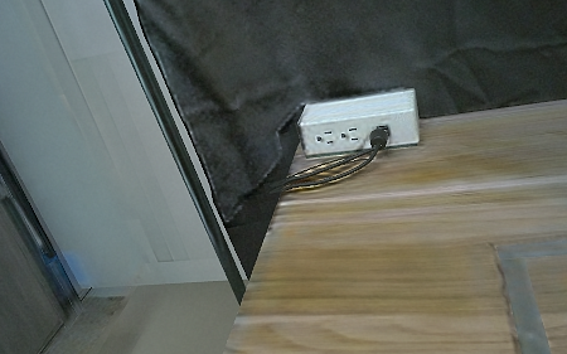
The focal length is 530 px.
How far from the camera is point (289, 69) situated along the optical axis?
676mm

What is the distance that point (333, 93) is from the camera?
2.288ft

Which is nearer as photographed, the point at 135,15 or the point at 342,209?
the point at 342,209

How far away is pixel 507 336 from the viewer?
365 millimetres

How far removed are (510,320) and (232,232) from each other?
49.6 cm

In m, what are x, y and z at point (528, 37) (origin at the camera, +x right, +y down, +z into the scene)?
(0.279, -0.159, 0.606)

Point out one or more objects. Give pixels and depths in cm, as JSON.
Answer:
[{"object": "white power outlet box", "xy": [347, 120], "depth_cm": 62.2}]

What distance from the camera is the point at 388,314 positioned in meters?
0.408

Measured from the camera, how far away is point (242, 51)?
2.177ft

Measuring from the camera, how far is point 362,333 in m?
0.399

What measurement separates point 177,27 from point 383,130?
0.285 m

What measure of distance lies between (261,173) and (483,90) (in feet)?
1.026

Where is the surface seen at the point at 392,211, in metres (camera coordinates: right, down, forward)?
(0.107, 0.033, 0.523)

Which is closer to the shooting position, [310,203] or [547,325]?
[547,325]

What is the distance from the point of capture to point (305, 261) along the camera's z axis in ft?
1.600

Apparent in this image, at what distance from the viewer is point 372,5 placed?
0.602 metres

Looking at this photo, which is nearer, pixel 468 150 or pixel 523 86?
pixel 468 150

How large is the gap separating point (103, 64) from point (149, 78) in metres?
0.956
